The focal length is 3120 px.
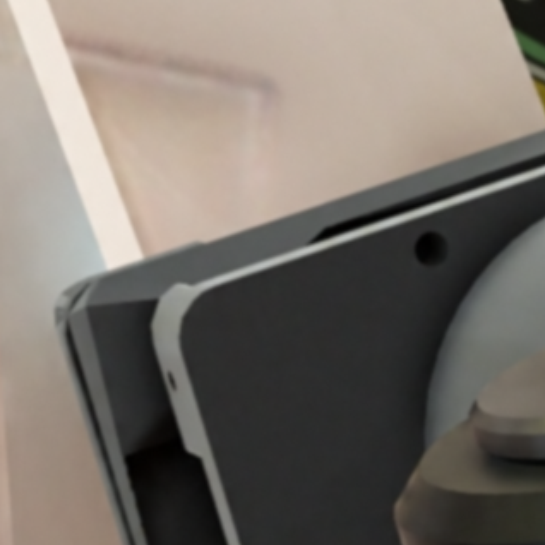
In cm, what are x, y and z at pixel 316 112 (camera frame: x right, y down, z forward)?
(0.6, -2.3, 45.5)

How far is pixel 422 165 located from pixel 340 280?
4.36 inches

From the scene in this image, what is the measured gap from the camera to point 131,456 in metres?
0.366

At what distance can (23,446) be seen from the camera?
0.559 meters

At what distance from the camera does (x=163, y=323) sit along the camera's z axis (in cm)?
35.1

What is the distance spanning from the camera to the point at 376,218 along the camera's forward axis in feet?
1.167

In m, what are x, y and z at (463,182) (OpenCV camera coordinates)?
(0.022, -0.010, 0.358)

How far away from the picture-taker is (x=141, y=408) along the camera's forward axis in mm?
361

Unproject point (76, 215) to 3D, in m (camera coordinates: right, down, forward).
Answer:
(-0.036, -0.010, 0.568)

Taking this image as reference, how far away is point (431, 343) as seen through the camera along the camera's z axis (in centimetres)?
35.1

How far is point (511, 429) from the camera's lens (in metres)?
0.246

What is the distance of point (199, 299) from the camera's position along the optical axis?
344mm

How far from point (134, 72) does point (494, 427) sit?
20.9 cm

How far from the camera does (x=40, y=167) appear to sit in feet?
1.866

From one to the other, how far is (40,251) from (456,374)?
23.1cm
